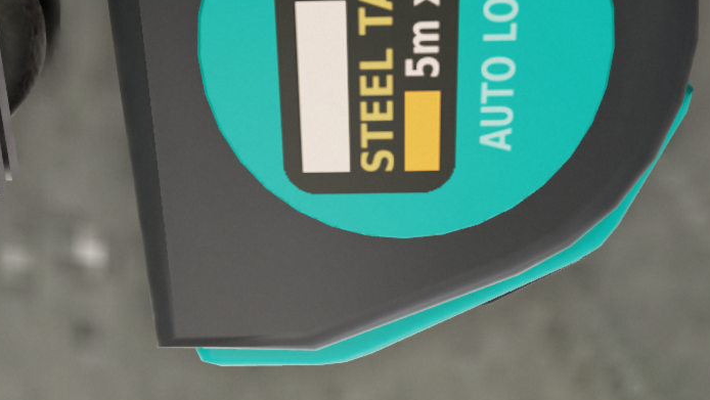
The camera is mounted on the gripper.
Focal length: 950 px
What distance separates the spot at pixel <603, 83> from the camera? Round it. ~0.11 m
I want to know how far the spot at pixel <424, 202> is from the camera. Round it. ~0.12 m
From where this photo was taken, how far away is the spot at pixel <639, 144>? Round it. ~0.12 m
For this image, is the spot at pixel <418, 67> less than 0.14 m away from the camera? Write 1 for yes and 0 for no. 1
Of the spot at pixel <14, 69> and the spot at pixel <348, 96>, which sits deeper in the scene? the spot at pixel <14, 69>
